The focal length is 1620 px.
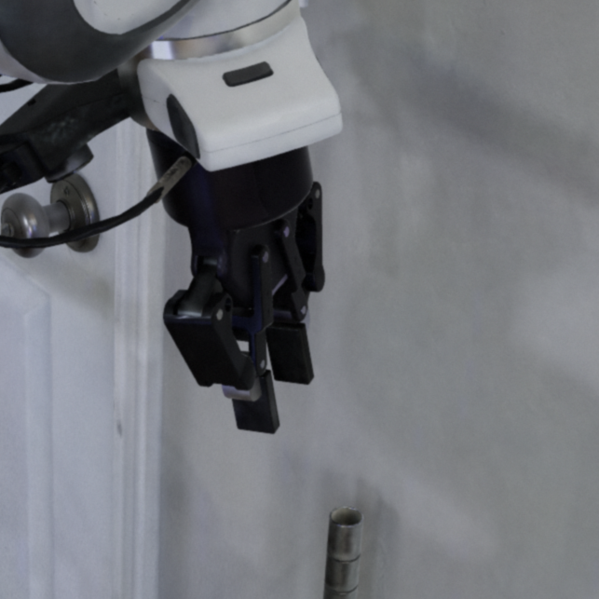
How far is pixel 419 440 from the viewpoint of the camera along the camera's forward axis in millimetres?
1019

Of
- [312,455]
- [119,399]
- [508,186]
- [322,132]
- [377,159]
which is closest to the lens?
[322,132]

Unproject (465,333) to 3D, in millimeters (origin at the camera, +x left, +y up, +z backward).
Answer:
(-98, -20, -957)

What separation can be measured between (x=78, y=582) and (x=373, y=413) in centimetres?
53.9

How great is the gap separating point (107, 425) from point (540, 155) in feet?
1.972

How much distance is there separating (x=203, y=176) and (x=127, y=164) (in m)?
0.452

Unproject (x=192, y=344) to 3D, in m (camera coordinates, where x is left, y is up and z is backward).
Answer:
(0.051, -0.021, -0.772)

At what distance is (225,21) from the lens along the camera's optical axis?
2.300 ft

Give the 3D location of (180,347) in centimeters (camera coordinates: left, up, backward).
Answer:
(5.7, -2.3, -77.8)

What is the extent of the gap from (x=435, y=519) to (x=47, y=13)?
1.687ft

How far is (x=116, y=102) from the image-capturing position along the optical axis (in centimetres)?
76.0

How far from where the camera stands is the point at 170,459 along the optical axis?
4.188 feet

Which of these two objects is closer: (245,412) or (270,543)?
(245,412)

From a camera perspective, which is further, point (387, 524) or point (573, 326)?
point (387, 524)

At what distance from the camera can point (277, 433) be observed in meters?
1.146

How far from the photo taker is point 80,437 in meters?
1.410

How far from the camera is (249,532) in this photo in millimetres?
1211

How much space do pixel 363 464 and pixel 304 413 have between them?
6.4 cm

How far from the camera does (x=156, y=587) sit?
1350 millimetres

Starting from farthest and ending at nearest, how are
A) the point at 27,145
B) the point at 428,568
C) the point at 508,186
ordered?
the point at 428,568
the point at 508,186
the point at 27,145

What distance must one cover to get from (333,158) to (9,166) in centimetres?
31.5

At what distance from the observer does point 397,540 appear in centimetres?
106.6
